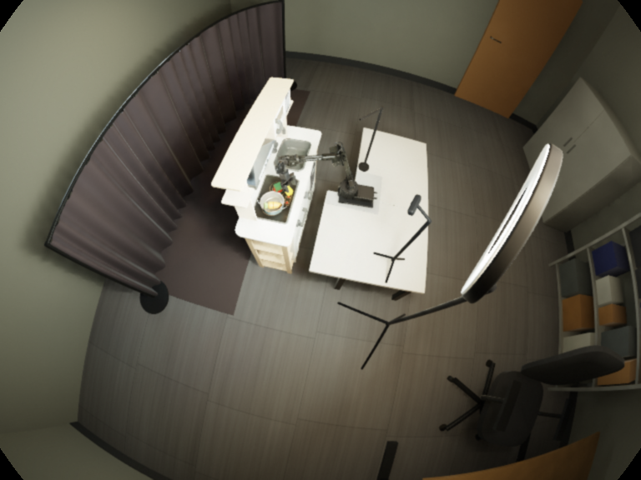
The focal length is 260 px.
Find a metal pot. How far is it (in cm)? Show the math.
Location: (270, 195)
Edge pixels: (266, 192), (279, 213)
Size in pixels = sqrt((279 - 266)^2 + (213 - 192)^2) = 25 px
Real size: about 12.9 cm
Distance = focal length * real size / size in pixels = 260 * 12.9 / 25 = 134.2 cm
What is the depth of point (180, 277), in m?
1.70
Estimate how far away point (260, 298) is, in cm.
169.2
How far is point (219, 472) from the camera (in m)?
1.18
